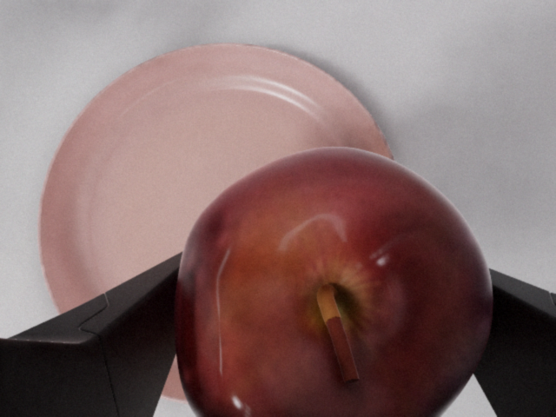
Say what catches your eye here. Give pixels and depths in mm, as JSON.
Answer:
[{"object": "red apple", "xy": [349, 306], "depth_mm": 77}]

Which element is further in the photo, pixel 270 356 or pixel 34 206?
pixel 34 206

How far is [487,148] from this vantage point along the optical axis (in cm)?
21.6

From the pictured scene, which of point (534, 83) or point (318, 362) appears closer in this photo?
point (318, 362)

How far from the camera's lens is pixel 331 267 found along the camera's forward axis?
0.076 meters

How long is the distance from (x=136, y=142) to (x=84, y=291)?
3.72 inches

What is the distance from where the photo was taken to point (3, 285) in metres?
0.205

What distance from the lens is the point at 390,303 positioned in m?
0.070

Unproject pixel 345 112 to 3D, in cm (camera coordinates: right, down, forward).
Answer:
(4.1, -5.8, 20.4)

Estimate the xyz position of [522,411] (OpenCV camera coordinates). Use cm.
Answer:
(5.3, 4.4, 7.4)

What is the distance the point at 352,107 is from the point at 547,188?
13.4cm

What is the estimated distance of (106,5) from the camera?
0.785ft

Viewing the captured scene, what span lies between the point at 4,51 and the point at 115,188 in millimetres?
132

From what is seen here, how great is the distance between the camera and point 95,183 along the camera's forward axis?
0.208m

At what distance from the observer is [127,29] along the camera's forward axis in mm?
235

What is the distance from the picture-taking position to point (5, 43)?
0.235 metres

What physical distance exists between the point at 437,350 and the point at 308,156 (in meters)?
0.047

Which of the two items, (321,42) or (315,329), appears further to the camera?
(321,42)
